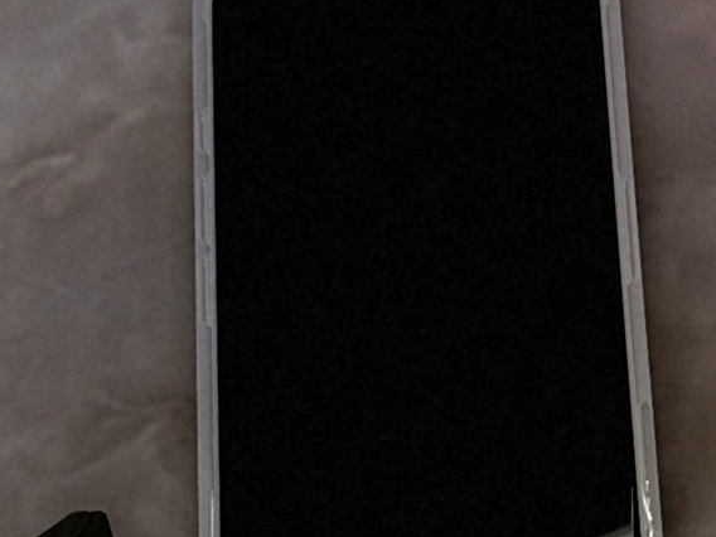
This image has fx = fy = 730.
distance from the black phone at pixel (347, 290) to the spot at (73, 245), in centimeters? 5.5 centimeters
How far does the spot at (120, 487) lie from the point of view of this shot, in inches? Maybe 5.5 inches.
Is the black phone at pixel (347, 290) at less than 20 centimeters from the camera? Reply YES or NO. YES.
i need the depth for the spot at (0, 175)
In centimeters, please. It's roughly 14.4 centimeters from the lens.
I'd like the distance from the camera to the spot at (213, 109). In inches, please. About 5.0 inches.
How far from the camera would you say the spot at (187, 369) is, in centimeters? Maybe 14.0 centimeters.
